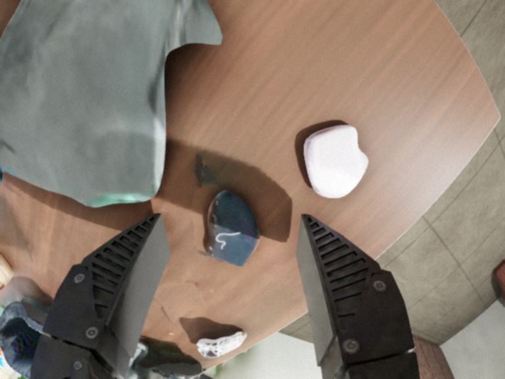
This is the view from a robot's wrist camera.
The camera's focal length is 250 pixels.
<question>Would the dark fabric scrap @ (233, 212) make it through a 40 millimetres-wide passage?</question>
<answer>Yes</answer>
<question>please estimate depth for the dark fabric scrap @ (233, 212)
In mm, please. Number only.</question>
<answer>123</answer>
